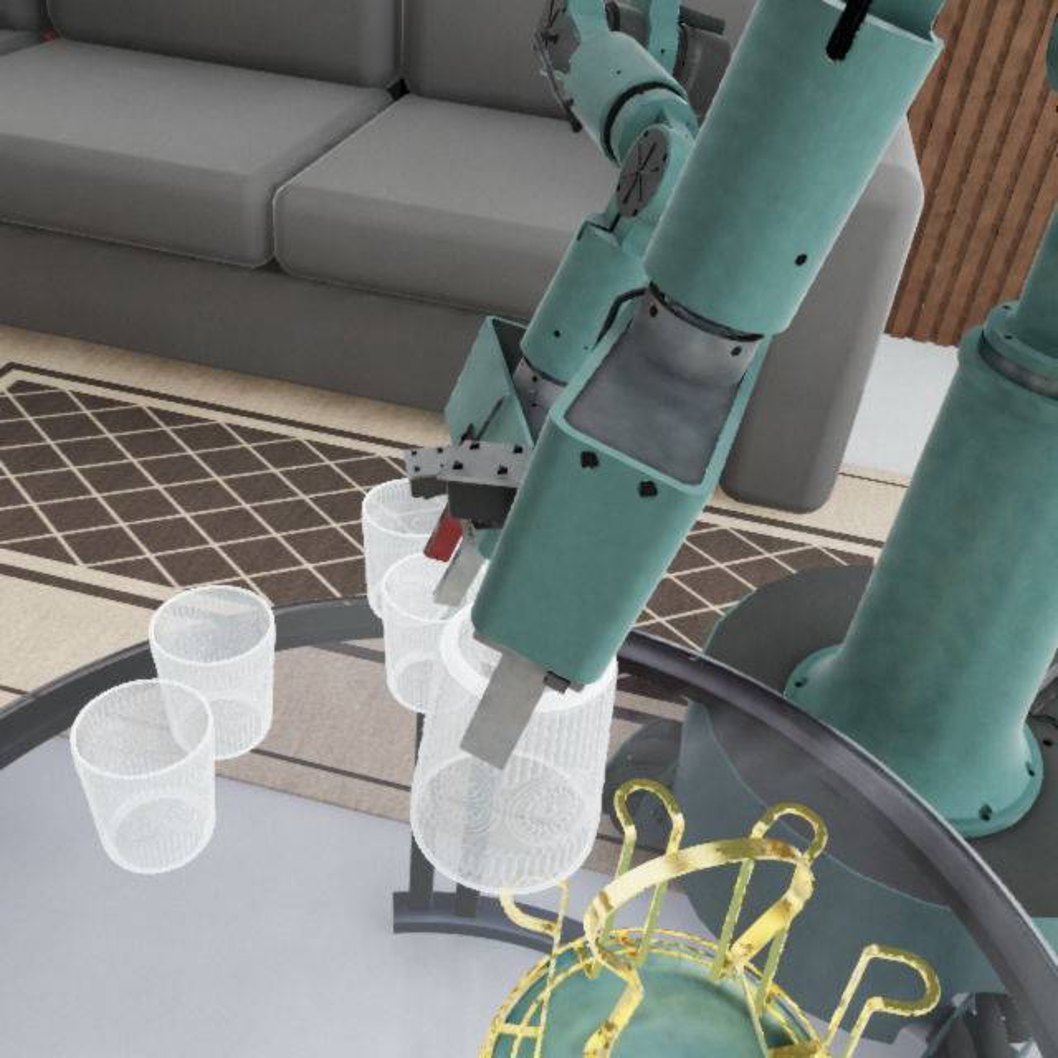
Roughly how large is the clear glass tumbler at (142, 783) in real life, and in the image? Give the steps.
Physical size ≈ 11.6 cm
Edge pixels: (142, 679), (142, 872)
Size in the image = 872 - 679 = 193 px
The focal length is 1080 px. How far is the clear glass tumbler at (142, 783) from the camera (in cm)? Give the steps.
Distance = focal length * physical size / size in the image = 1080 * 11.6 / 193 = 64.9 cm
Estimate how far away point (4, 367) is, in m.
1.984
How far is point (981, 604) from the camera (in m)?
0.871
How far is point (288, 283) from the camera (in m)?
1.805
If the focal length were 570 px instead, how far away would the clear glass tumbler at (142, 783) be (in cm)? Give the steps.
Distance = focal length * physical size / size in the image = 570 * 11.6 / 193 = 34.3 cm
